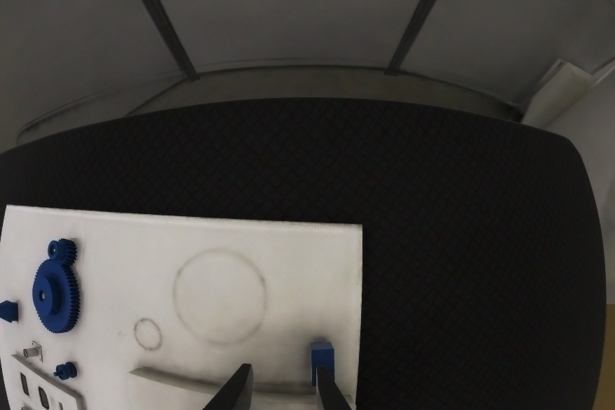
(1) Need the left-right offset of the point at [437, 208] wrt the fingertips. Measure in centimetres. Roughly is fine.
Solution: Right by 11cm
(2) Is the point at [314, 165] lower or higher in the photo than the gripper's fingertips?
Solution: Higher
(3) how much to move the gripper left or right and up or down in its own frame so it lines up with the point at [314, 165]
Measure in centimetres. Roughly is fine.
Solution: Right by 2cm, up by 8cm
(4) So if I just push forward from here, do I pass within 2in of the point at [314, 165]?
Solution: No
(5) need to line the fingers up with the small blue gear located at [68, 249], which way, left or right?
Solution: Left
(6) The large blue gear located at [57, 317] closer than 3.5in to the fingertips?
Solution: No
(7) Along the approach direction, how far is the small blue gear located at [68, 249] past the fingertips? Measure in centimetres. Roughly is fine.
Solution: 5cm
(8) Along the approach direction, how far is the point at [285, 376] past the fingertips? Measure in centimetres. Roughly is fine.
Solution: 2cm
